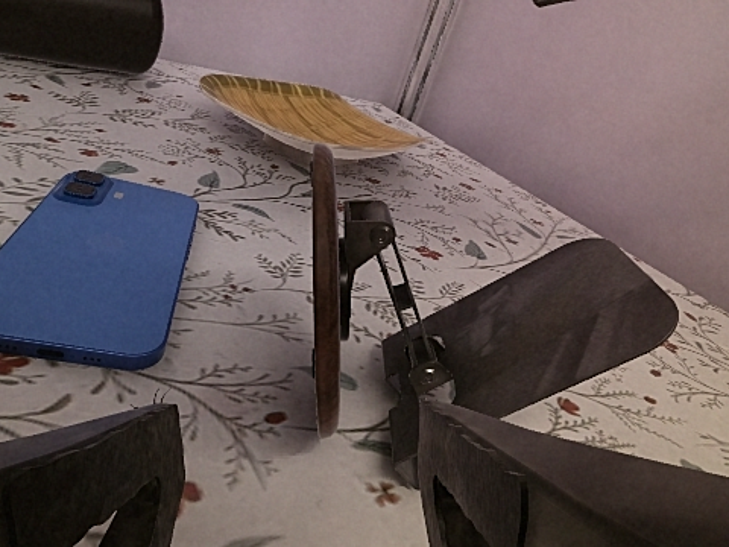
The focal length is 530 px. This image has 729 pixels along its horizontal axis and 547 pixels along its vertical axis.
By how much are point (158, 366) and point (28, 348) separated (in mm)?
43

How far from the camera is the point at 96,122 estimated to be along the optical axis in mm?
380

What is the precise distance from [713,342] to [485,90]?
464 millimetres

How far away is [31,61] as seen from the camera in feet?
1.494

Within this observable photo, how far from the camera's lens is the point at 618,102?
1.952ft

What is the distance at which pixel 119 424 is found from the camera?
0.215ft

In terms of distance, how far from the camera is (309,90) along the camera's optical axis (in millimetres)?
552

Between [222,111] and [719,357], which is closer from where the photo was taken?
[719,357]

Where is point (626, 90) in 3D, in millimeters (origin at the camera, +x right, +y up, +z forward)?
(278, 195, 588)

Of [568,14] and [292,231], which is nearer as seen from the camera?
[292,231]

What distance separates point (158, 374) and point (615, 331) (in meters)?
0.152

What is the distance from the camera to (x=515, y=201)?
1.845 feet

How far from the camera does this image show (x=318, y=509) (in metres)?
0.162

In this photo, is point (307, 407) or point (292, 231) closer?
point (307, 407)

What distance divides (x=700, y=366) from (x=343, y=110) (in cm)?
38.9

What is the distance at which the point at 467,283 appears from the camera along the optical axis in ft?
1.129

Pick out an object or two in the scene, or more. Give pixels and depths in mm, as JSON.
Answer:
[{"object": "phone stand", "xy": [602, 313], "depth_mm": 175}]

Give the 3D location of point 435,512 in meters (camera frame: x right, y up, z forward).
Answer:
(0.010, -0.035, 0.080)
